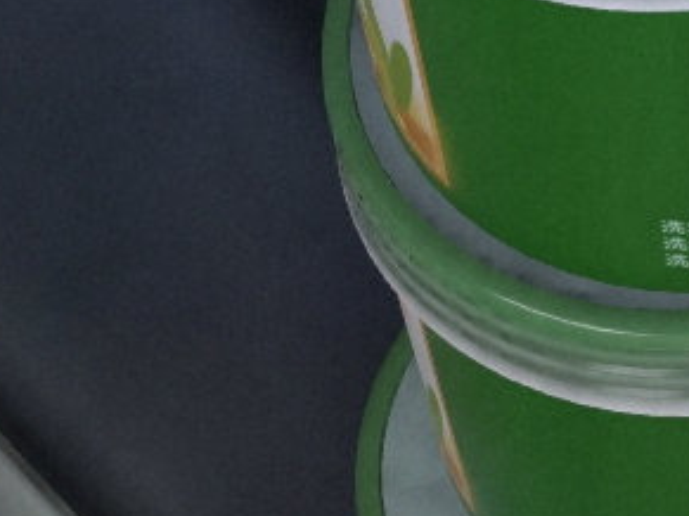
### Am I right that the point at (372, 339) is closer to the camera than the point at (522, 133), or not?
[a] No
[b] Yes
a

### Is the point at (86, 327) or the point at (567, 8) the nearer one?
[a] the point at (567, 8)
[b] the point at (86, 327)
a

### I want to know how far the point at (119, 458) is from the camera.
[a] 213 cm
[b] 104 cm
b

